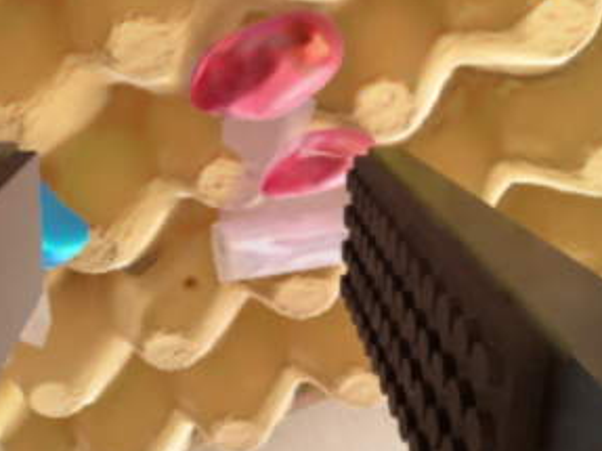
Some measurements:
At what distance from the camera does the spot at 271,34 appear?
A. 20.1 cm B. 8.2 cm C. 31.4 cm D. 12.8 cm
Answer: A. 20.1 cm
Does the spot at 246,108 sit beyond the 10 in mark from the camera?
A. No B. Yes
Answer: A. No
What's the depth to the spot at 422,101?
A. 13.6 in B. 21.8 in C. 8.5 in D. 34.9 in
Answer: C. 8.5 in
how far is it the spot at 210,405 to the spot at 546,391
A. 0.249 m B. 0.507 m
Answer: A. 0.249 m
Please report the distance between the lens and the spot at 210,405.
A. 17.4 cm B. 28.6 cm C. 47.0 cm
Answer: B. 28.6 cm
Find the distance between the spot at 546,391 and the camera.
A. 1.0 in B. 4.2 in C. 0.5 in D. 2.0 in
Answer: D. 2.0 in
